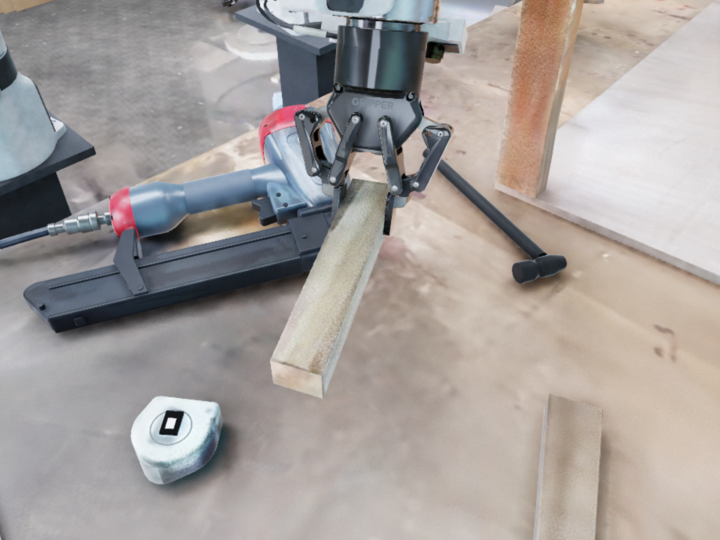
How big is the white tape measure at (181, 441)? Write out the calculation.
Physical size ≈ 6.9 cm
Opposite edges: (131, 436), (216, 446)
Apparent size = √((216 − 131)² + (446 − 436)²) = 86 px
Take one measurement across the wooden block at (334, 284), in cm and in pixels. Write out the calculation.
Physical size ≈ 4.8 cm
Opposite edges: (308, 275), (362, 295)
Apparent size = √((362 − 308)² + (295 − 275)²) = 58 px
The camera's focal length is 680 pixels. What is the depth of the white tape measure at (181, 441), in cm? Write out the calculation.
Depth = focal length × physical size / apparent size = 680 × 6.9 / 86 = 54.6 cm
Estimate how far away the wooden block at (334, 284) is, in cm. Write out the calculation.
Depth = focal length × physical size / apparent size = 680 × 4.8 / 58 = 56.3 cm
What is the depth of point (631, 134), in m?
0.864
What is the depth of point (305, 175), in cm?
75.9
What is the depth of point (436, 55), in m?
0.618
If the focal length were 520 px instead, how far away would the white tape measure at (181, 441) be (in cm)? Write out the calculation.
Depth = focal length × physical size / apparent size = 520 × 6.9 / 86 = 41.7 cm
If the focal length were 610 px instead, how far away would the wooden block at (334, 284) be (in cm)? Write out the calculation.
Depth = focal length × physical size / apparent size = 610 × 4.8 / 58 = 50.5 cm
